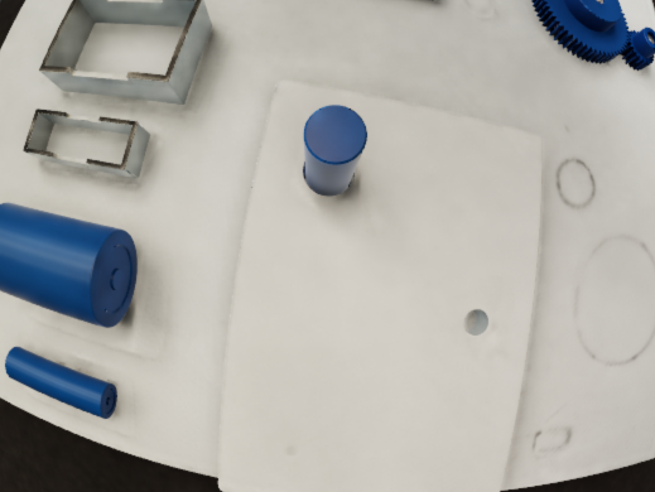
Between the thin blue rod at 82,395 and the small blue gear at 634,56, the one more in the foreground is the thin blue rod.
Along the camera's viewing axis, the large blue gear at 573,9 is 141 mm out.
The distance from the thin blue rod at 82,395 to the blue cylindrical peg at 331,144 is 126 mm.
The blue cylindrical peg at 331,144 sits 93 mm from the camera.
Straight-line distance, the small blue gear at 634,56 to the large blue gear at 573,9: 47 mm.
Pixel 210,194 appears at a camera distance of 142 mm.
In this image, the depth of the thick blue cylinder at 18,239 is roughly 105 mm.
The camera is separated from pixel 645,62 by 144 mm.
